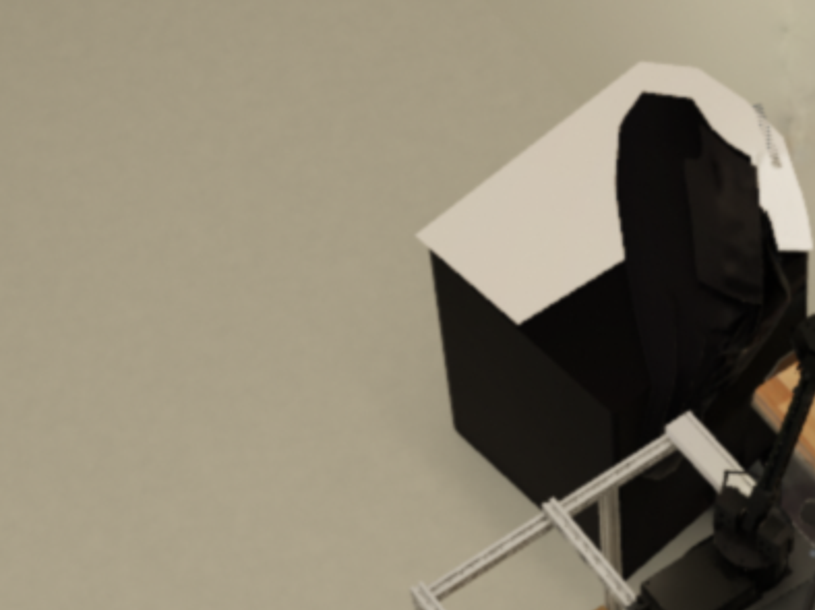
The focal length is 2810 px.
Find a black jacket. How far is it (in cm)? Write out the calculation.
Pixel: (735, 300)
Edge pixels: (689, 97), (717, 400)
Size in pixels = √((717 - 689)² + (400 - 97)²) = 304 px
Physical size ≈ 45.6 cm
Distance from the camera = focal length × physical size / size in pixels = 2810 × 45.6 / 304 = 421.5 cm
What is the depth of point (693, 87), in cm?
408.5
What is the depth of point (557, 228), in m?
3.975
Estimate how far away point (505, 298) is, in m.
3.921
